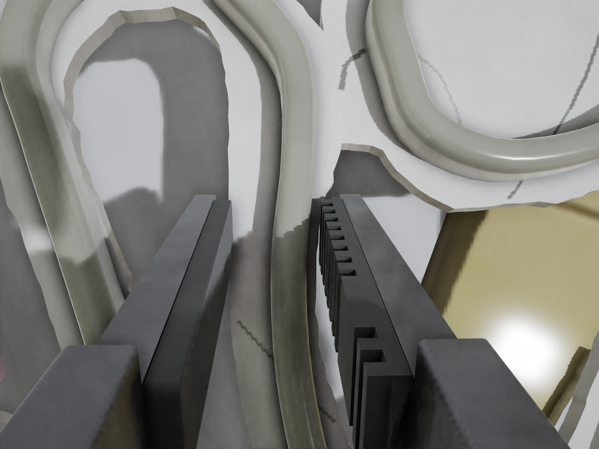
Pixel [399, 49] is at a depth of 93 mm.
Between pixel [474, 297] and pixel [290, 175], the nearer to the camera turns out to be pixel [290, 175].
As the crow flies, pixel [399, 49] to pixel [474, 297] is 84 mm.
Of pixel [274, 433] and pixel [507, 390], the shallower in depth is pixel [507, 390].
